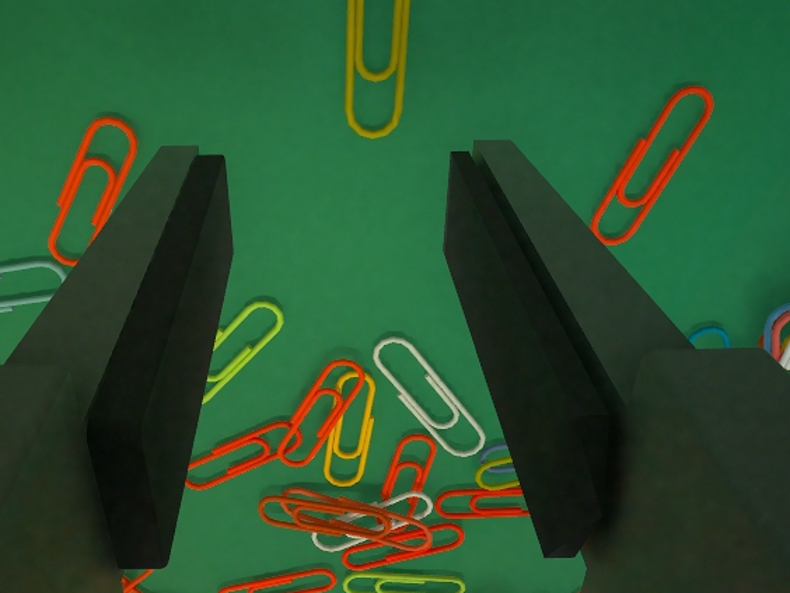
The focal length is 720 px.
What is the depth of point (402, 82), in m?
0.106
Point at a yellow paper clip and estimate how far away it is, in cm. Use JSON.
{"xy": [355, 35], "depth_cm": 10.3}
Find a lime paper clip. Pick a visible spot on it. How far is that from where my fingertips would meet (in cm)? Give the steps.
Where the fingertips would meet: at (337, 202), depth ≈ 8.2 cm
Lime paper clip: at (395, 576), depth ≈ 16.1 cm
Forward = object depth - fingertip depth = 16.1 - 8.2 = 7.9 cm
Right of the fingertips ≈ 1.4 cm
Down from the fingertips ≈ 7.3 cm
Total distance = sqrt(forward^2 + right^2 + down^2) = sqrt(7.9^2 + 1.4^2 + 7.3^2) = 10.8 cm
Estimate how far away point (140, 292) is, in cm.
5.3
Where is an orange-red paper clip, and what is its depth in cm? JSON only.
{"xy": [416, 482], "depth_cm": 14.7}
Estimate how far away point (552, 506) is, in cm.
4.5
